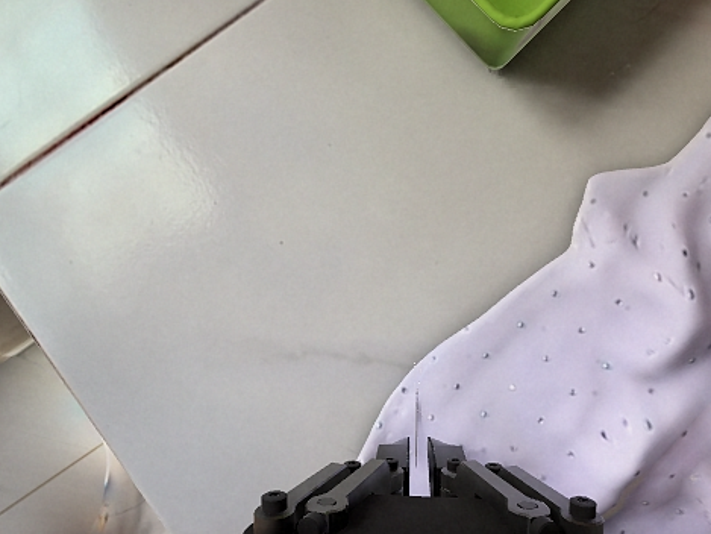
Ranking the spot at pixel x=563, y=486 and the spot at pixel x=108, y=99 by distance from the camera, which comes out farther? The spot at pixel x=108, y=99
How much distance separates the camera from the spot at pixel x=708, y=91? 23.9 centimetres
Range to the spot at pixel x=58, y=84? 27.7 centimetres
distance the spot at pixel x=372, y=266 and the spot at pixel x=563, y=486 14.7 centimetres
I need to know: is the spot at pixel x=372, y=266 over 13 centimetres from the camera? Yes
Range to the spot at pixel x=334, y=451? 24.9 centimetres
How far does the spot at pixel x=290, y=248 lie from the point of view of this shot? 25.8 centimetres
